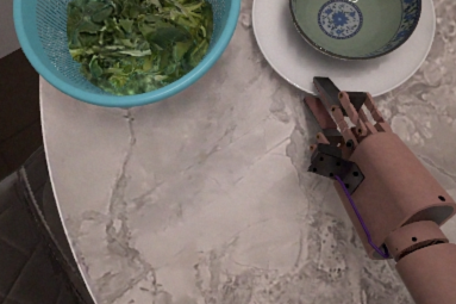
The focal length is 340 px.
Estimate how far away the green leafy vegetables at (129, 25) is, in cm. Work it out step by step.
Real size ≈ 20.1 cm
Edge pixels: (66, 35), (213, 12)
Size in the image = √((213 − 66)² + (35 − 12)²) = 149 px
Depth = focal length × real size ÷ size in the image = 340 × 20.1 ÷ 149 = 45.9 cm
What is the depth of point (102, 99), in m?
0.363
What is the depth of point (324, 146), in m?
0.329
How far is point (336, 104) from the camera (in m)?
0.366
